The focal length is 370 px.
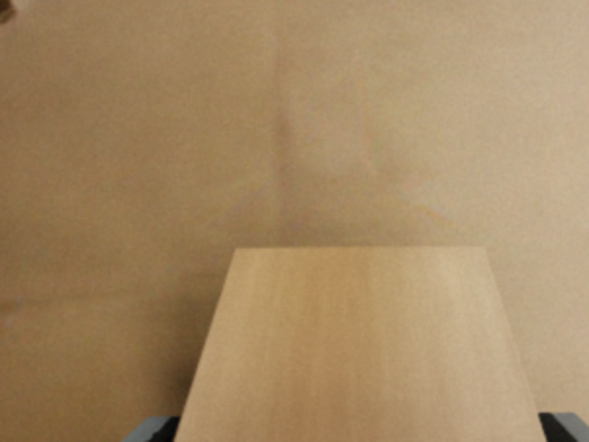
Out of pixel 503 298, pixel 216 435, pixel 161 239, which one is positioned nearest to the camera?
pixel 216 435

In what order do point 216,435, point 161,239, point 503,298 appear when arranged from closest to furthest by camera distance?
point 216,435, point 503,298, point 161,239

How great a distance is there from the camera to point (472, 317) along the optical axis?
69 mm

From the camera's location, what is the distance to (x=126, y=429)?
15.4cm

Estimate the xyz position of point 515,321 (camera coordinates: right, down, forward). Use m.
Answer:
(0.086, 0.038, 0.129)

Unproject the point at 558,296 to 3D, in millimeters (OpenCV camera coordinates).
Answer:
(103, 29, 127)

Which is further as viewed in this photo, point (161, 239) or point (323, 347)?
point (161, 239)

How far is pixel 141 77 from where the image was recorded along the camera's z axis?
17.2 cm

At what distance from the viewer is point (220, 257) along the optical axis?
156 millimetres

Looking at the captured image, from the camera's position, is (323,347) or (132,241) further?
(132,241)

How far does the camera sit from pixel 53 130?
0.175 meters

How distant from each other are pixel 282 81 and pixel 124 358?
0.127 metres

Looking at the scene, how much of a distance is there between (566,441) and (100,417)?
0.508 feet

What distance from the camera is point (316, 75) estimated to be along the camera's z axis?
0.517 feet

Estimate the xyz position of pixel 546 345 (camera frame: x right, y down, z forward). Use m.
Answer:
(0.096, 0.047, 0.126)

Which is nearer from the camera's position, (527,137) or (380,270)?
(380,270)

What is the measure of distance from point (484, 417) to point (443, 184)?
0.101 meters

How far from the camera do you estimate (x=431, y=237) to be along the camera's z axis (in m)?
0.140

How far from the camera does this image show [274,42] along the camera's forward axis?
16.3 cm

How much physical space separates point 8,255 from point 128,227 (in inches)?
1.83

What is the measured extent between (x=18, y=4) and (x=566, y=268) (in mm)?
261

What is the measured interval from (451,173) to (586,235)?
0.192 ft

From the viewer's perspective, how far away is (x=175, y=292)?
15.7 cm
